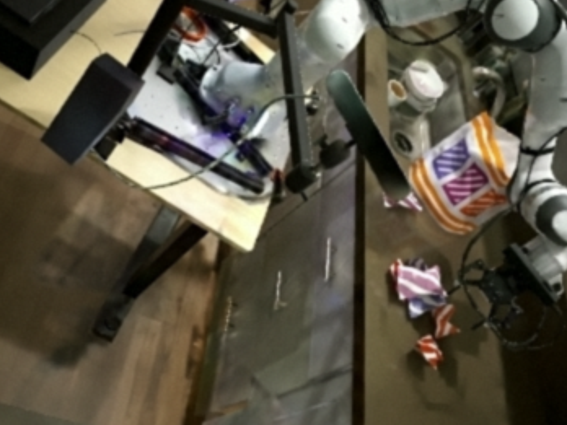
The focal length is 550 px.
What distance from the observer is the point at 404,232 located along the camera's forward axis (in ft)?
4.76

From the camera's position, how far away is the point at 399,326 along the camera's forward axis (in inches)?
50.00

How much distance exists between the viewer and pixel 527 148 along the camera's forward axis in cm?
114.8

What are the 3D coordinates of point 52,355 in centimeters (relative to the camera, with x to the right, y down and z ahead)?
(-72.5, 45.1, 166.2)

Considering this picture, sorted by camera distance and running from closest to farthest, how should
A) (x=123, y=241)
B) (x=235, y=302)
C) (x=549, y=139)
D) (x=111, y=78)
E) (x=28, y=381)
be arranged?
(x=111, y=78) → (x=549, y=139) → (x=28, y=381) → (x=235, y=302) → (x=123, y=241)

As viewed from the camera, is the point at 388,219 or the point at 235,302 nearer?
the point at 388,219

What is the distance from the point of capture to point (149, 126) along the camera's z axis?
44.99 inches

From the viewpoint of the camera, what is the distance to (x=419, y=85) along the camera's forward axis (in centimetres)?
217.5

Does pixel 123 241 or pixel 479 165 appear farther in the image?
pixel 123 241

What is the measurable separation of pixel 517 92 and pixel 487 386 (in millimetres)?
1177

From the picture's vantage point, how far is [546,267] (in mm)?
1132

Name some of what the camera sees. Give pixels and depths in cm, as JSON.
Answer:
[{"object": "white container", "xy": [426, 75], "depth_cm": 217.2}]

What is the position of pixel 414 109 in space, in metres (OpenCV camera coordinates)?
(0.492, -0.386, 2.114)

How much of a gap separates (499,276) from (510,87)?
45.14 inches

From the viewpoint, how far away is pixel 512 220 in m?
1.79

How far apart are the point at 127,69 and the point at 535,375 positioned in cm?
128.3

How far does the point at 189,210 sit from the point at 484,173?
2.532 ft

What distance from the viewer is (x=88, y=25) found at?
48.60 inches
